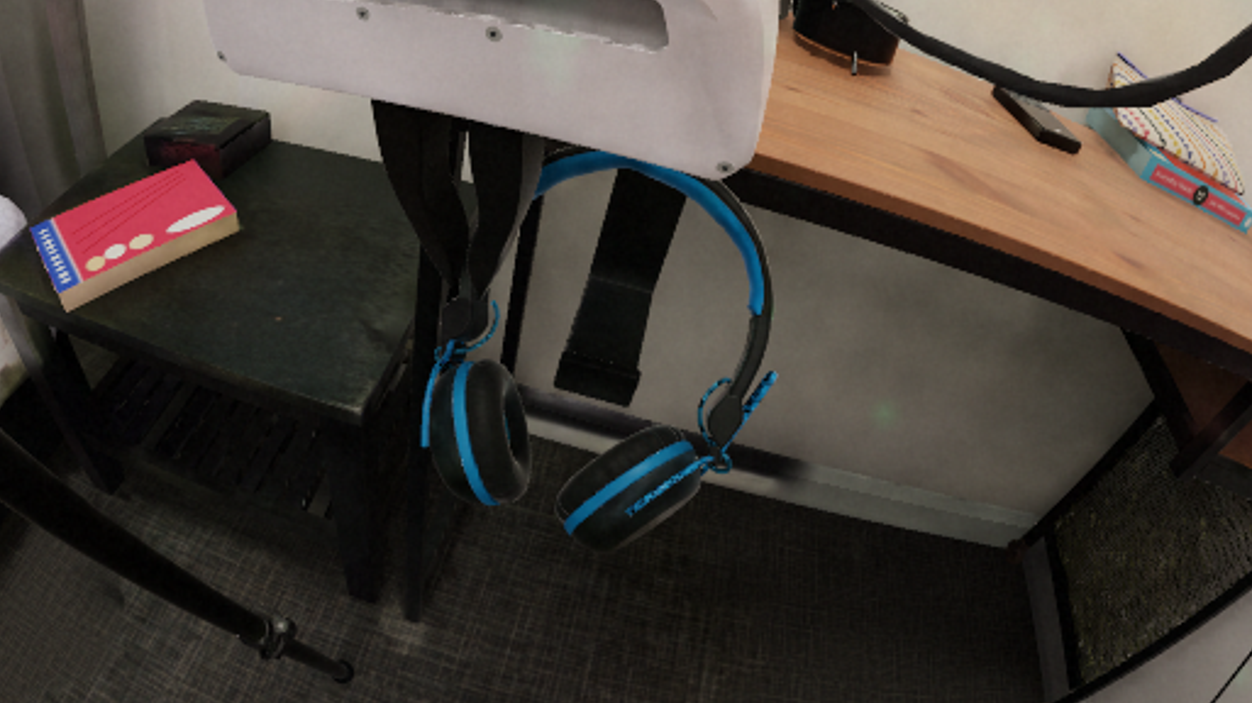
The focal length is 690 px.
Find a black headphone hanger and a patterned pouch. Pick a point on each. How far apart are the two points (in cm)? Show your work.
Black headphone hanger: at (628, 228), depth ~ 37.6 cm
Patterned pouch: at (1189, 130), depth ~ 49.8 cm
Offset in the image plane ~ 63.7 cm
Depth offset = 49.8 - 37.6 = 12.2 cm
Distance = sqrt(offset in the image plane**2 + depth offset**2) = sqrt(63.7**2 + 12.2**2) = 64.9 cm
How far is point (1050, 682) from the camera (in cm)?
82.2
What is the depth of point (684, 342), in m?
0.946
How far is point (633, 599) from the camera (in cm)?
91.9
